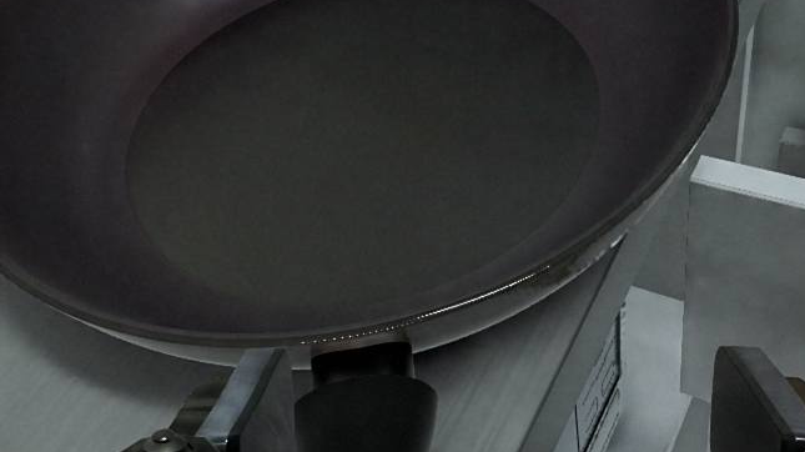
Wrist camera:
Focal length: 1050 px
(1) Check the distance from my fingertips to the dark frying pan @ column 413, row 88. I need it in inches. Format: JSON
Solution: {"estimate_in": 11.5}
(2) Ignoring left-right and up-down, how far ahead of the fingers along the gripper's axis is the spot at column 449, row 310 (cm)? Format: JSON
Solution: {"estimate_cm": 12.3}
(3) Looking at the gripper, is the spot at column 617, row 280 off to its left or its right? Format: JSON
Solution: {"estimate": "right"}
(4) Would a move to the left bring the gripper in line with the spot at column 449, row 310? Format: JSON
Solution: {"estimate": true}
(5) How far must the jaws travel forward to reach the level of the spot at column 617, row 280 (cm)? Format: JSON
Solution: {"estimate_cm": 21.7}
